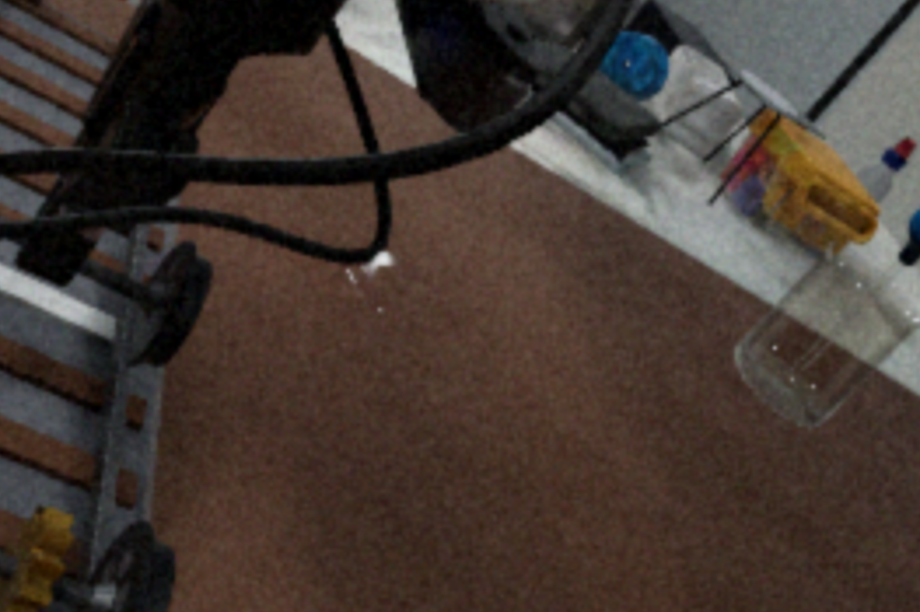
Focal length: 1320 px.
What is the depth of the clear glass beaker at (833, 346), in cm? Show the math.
Real size ≈ 8.7 cm
Edge pixels: (783, 297), (867, 380)
Size in the image = √((867 - 783)² + (380 - 297)²) = 118 px
Depth = focal length × real size / size in the image = 1320 × 8.7 / 118 = 97.3 cm
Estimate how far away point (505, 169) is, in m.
1.102
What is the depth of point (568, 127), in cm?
132.4
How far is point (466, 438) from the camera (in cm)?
71.1
